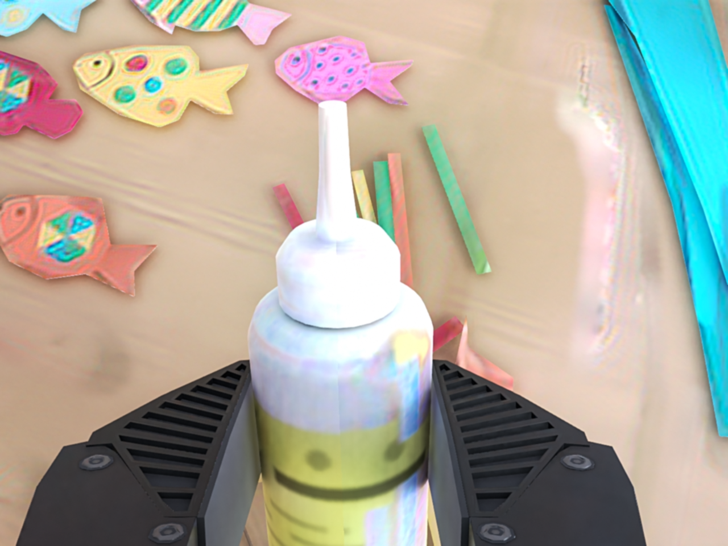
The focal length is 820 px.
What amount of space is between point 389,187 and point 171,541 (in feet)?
0.693

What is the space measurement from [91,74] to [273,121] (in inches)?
3.06

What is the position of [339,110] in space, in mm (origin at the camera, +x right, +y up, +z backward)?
(-4, 29, -146)

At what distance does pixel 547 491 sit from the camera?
131mm

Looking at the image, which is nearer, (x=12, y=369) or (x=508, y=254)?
(x=12, y=369)

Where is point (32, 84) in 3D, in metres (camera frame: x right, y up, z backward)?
(-0.134, 0.076, -0.331)

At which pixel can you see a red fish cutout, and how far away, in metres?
(16, 98), 0.327 metres

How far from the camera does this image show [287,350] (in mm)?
157

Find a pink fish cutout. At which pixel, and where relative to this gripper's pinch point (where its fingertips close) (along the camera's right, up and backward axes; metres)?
(339, 56), offset (-0.005, 0.123, -0.152)

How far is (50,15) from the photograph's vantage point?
34.8 cm

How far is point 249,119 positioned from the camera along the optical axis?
0.329 meters

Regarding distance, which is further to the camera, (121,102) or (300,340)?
(121,102)

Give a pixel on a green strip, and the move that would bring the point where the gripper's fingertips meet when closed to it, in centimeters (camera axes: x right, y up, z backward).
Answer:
(480, 260), offset (4.7, 3.7, -11.0)

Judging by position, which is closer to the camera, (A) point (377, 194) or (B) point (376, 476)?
(B) point (376, 476)

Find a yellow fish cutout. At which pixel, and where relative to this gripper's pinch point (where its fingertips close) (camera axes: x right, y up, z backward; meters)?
(136,74), offset (-0.089, 0.114, -0.145)

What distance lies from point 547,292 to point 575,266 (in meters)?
0.016

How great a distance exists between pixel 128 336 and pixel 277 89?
120 mm

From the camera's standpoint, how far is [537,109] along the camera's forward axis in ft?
1.099

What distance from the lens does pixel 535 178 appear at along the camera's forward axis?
1.047ft

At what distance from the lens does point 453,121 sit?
331mm

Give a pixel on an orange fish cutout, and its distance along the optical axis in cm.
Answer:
[25,239], 29.7 cm

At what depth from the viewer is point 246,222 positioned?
307 mm
